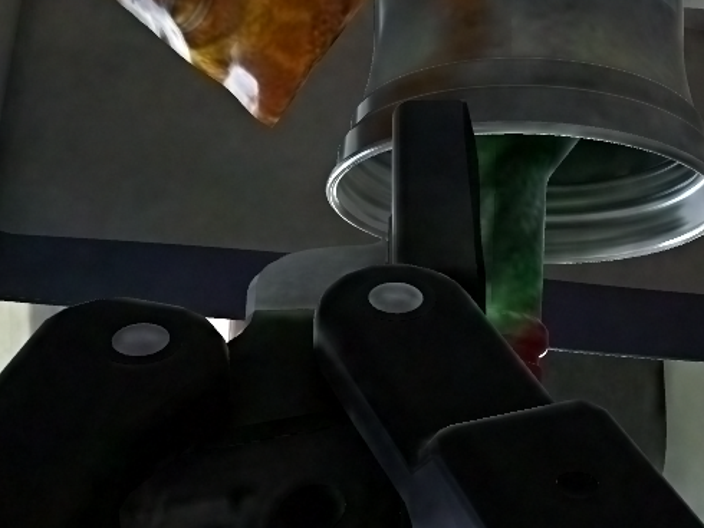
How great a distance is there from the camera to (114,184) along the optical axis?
0.546 metres

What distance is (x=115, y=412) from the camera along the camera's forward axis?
4.33 inches

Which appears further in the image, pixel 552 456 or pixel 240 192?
pixel 240 192

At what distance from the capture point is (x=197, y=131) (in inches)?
21.81

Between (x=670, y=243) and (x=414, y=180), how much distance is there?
0.959ft

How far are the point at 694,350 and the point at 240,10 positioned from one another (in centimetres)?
23.6

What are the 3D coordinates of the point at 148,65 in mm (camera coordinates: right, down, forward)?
(-69, -67, 559)

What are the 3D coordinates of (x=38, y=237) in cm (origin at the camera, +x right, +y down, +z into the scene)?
(-10.1, -0.9, 53.8)

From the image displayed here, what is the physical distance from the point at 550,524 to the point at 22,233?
1.515 ft

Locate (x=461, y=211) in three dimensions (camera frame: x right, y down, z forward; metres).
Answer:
(0.009, -0.004, 0.140)

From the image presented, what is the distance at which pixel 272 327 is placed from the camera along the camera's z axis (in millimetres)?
129

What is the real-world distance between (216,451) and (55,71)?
0.455 m

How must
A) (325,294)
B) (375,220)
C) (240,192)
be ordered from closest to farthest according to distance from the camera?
(325,294) < (375,220) < (240,192)

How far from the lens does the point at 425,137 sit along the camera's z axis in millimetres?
153

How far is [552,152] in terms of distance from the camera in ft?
1.278

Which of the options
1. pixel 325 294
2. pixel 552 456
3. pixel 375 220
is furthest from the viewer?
pixel 375 220

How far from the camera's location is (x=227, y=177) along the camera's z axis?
55.0 cm

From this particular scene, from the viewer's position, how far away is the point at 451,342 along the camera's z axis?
11.6 cm

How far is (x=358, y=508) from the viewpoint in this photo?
0.406ft

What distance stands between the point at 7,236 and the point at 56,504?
446 mm

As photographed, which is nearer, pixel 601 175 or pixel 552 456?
pixel 552 456

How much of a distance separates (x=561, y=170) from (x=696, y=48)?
0.155 m
